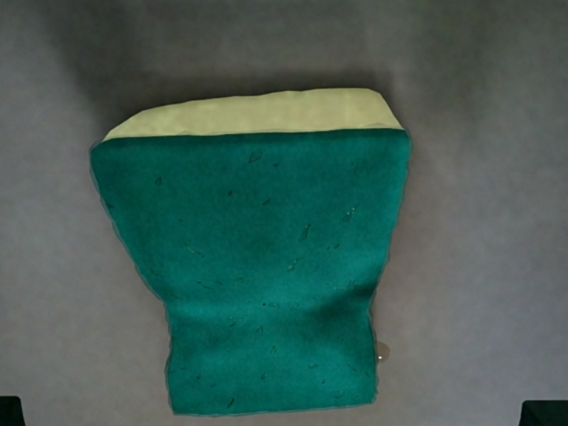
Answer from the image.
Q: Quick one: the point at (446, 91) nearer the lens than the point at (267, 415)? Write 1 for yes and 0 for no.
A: 1
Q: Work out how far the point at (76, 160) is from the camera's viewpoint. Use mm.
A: Approximately 126 millimeters.
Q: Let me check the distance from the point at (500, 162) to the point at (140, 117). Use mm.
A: That's roughly 99 millimeters.
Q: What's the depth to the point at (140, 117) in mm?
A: It's about 109 millimeters away.
